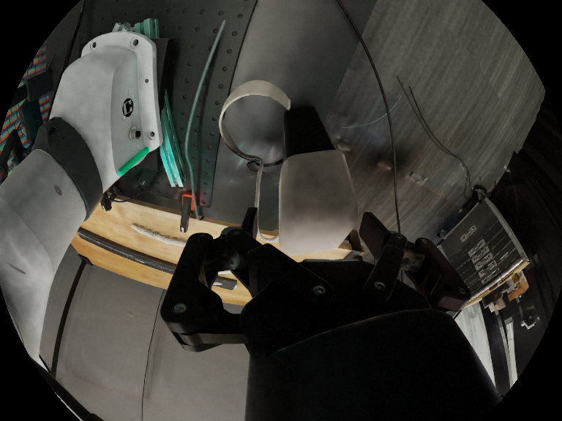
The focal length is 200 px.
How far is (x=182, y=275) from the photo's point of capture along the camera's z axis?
74 mm

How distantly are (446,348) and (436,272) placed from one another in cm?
8.2

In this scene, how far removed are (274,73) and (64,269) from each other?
1438 mm

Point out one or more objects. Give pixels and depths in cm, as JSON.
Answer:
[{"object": "white flexible rope", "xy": [149, 234], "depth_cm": 46.8}, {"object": "black channel bar", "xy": [136, 254], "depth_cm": 55.4}, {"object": "headset", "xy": [316, 202], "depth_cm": 13.3}]

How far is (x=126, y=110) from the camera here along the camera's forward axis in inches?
6.80

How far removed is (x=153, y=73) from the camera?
6.57 inches

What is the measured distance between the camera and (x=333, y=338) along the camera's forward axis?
0.116ft

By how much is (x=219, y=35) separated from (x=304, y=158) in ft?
0.644

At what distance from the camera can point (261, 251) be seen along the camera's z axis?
8.8cm

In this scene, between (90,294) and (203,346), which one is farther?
(90,294)

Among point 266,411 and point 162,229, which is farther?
point 162,229

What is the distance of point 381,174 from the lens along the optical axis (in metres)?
1.233

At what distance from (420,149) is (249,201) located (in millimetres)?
1266

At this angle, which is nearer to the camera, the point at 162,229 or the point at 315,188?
the point at 315,188

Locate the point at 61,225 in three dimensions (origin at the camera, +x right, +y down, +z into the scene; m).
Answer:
(-0.205, 0.014, 0.105)

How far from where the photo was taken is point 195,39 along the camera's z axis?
174 mm

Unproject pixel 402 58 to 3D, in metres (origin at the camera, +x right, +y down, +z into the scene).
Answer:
(0.624, -0.786, 0.685)

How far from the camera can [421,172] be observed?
1.206 metres
